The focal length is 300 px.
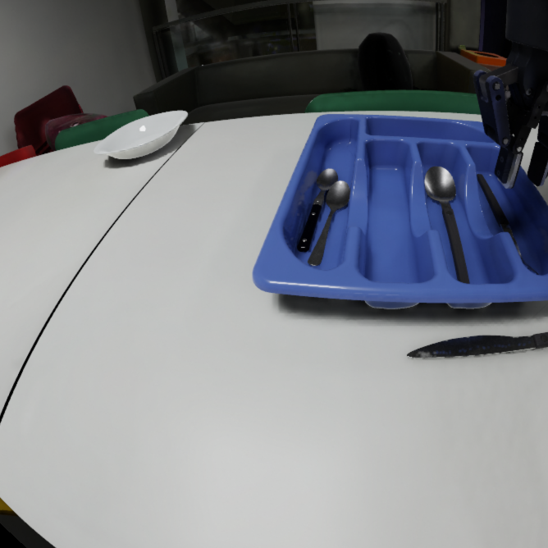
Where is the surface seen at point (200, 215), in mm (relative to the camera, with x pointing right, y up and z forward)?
(-94, 72, 373)

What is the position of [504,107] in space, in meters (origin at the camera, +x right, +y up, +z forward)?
(0.164, 0.113, 0.146)

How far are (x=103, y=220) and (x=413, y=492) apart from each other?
1.577 feet

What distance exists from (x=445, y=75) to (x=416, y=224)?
187.2 cm

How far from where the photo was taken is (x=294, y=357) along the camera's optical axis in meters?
0.228

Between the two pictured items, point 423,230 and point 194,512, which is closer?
point 194,512

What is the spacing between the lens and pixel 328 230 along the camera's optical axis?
1.003ft

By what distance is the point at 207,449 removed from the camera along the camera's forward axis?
0.189 meters

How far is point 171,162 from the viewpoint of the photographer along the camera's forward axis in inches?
19.82

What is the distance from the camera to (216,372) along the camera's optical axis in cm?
22.9

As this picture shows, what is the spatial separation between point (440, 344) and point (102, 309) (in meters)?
0.318

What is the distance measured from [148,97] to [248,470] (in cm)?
193.2

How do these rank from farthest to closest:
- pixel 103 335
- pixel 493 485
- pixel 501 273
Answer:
pixel 103 335 → pixel 501 273 → pixel 493 485

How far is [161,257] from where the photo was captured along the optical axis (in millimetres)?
331

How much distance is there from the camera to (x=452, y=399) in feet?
0.580

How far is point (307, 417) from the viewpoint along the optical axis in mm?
195

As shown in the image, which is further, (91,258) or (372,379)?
(91,258)
